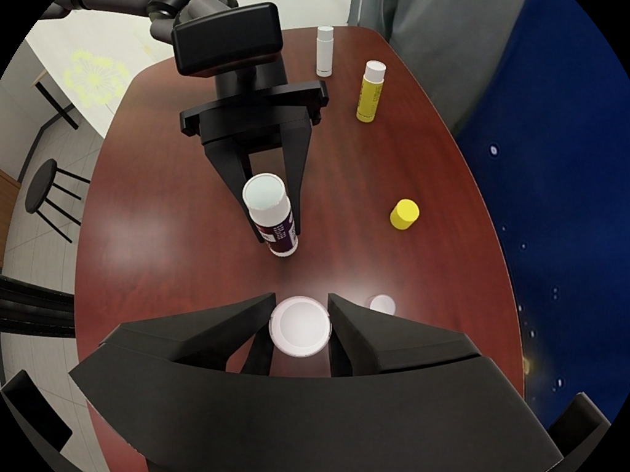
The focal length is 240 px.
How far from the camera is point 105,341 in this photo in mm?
28

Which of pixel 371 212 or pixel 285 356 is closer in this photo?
pixel 285 356

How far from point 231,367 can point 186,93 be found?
432 millimetres

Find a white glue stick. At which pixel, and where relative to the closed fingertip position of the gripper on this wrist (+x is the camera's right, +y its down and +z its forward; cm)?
(322,54), offset (1.8, -31.0, 19.0)

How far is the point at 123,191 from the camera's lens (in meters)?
0.274

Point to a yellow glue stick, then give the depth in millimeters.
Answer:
(370, 103), 271 millimeters

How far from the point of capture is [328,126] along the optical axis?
0.302 m

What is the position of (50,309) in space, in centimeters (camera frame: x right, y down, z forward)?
(-54.0, 15.0, 26.1)

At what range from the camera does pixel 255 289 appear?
0.234 m

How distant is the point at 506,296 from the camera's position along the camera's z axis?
8.95 inches

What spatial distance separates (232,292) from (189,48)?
0.709ft

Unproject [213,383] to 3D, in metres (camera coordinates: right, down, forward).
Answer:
(-0.014, 0.020, 0.026)

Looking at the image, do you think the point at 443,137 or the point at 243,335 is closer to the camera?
the point at 243,335

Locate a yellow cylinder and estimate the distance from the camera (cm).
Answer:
[400,220], 23.8 cm

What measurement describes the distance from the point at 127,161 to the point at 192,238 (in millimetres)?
204

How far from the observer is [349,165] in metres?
0.281

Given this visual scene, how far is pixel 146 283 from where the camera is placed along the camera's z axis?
0.234 m

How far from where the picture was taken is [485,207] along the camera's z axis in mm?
265

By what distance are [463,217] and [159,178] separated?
0.402 meters

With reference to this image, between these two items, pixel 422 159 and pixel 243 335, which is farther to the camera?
pixel 422 159
